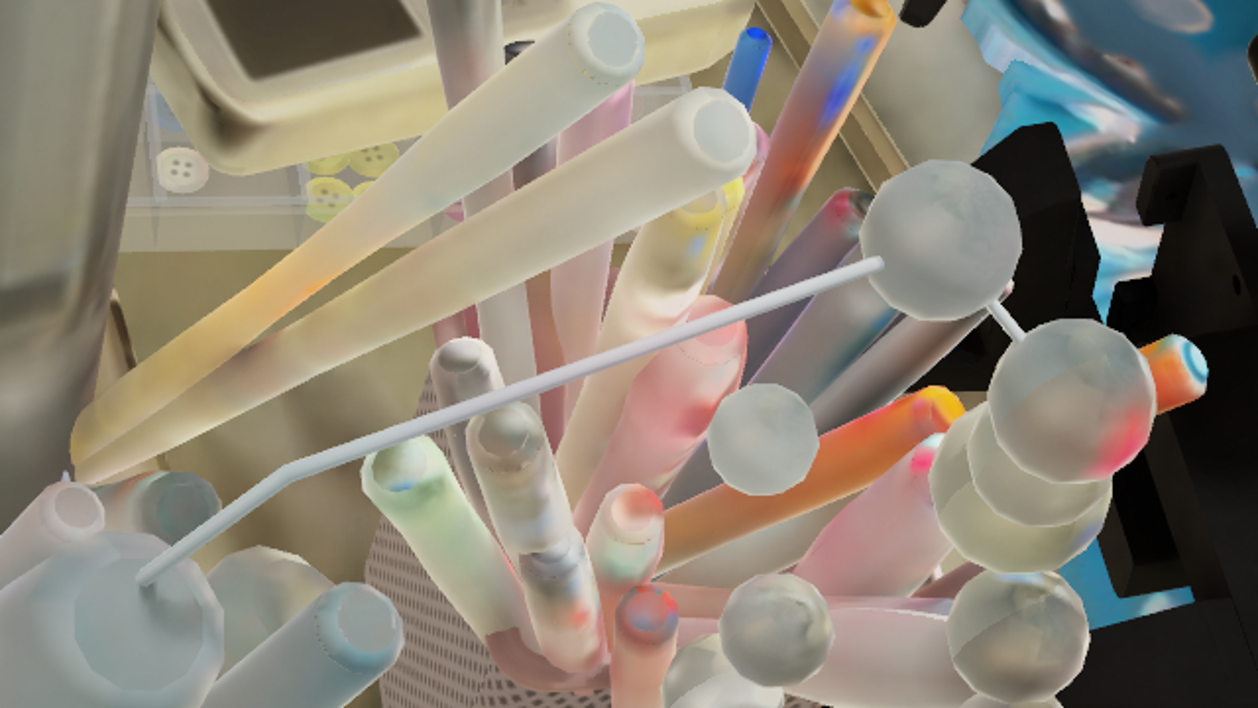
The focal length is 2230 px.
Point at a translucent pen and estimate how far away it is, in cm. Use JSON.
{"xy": [517, 449], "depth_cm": 27.8}
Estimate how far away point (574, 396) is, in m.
0.39
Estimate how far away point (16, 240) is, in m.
0.33
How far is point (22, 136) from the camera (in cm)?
30.7
